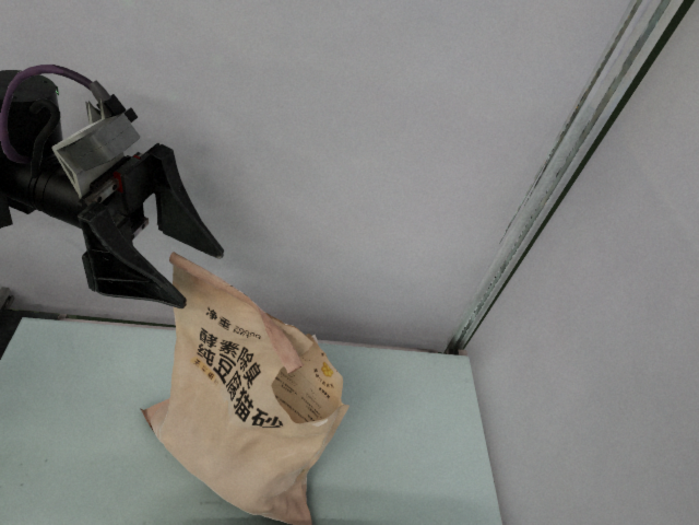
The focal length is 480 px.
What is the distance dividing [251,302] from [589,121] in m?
0.405

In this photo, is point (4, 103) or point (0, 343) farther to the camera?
point (0, 343)

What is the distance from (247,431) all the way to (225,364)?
0.080 m

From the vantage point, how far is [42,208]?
0.449 m

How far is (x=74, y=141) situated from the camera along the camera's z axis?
1.265 ft

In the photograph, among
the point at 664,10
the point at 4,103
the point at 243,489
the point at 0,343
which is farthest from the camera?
the point at 0,343

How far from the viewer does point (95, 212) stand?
393 millimetres

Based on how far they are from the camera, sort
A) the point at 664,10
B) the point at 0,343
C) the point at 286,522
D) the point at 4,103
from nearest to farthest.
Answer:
the point at 4,103 < the point at 664,10 < the point at 286,522 < the point at 0,343

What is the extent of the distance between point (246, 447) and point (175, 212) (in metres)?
0.269

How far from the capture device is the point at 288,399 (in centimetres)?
61.7

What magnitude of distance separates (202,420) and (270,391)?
0.126m

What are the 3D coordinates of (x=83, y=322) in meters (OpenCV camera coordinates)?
(-0.416, 0.093, 0.755)

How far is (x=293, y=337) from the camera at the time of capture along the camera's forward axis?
0.499m

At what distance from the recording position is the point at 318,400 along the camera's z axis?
1.922 feet

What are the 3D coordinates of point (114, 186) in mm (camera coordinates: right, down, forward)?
(-209, -68, 429)

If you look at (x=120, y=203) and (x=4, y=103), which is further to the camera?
(x=120, y=203)

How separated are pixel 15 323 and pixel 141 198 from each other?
0.431 meters

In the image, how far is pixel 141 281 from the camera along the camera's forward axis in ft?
1.476

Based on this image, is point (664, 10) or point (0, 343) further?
point (0, 343)

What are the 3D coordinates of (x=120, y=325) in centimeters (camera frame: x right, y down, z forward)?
(-36.2, 9.9, 76.3)

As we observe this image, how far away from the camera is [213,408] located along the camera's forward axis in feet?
1.839

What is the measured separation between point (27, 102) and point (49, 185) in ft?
0.245

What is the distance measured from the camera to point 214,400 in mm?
562
